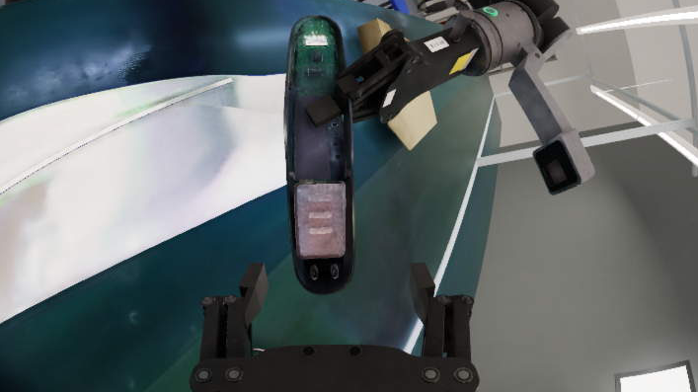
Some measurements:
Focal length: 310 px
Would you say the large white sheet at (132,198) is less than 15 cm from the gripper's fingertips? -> No.
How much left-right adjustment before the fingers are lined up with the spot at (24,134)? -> Left 27.0 cm.
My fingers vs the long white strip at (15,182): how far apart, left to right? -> Left 26.5 cm.
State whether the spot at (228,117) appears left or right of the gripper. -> Left.
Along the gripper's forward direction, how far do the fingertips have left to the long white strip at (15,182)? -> Around 1.8 cm.
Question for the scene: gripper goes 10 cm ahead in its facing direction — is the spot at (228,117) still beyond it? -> Yes.
